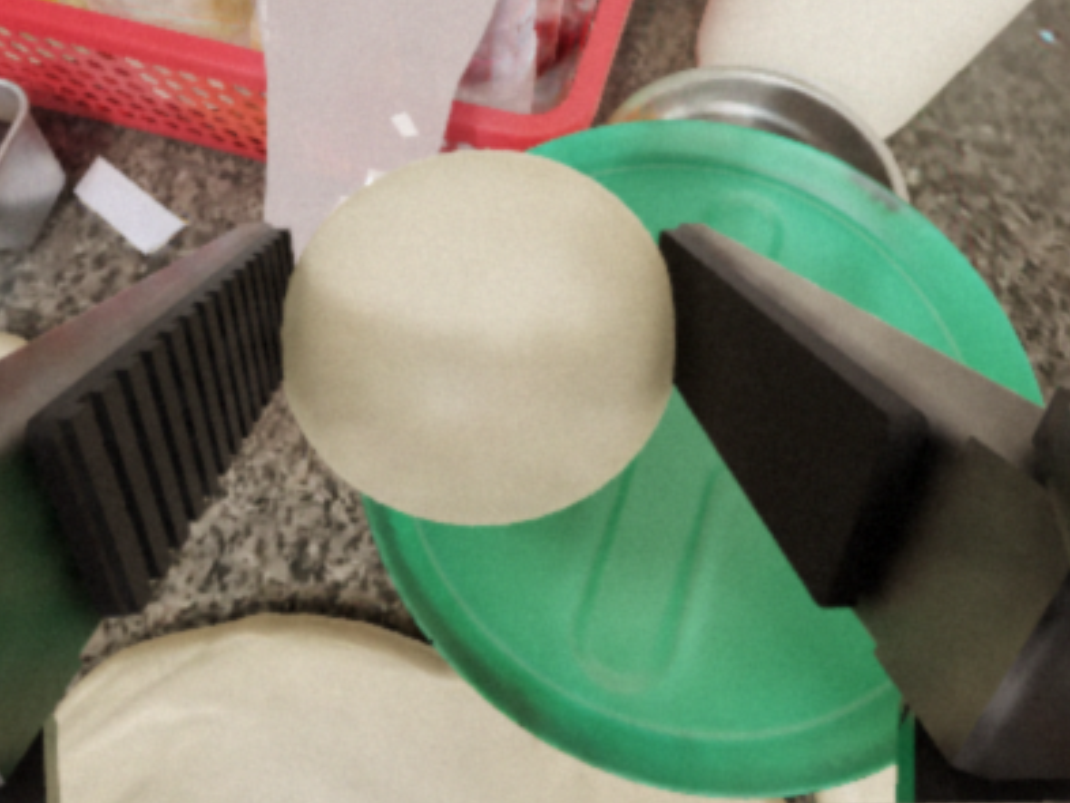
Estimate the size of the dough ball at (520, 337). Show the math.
True span: about 5.8 cm
Edges: (281, 337), (674, 337)
Span in the image = 674 - 281 = 393 px
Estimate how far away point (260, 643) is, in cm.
28.7
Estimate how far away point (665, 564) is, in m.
0.144
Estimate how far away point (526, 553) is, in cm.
14.4
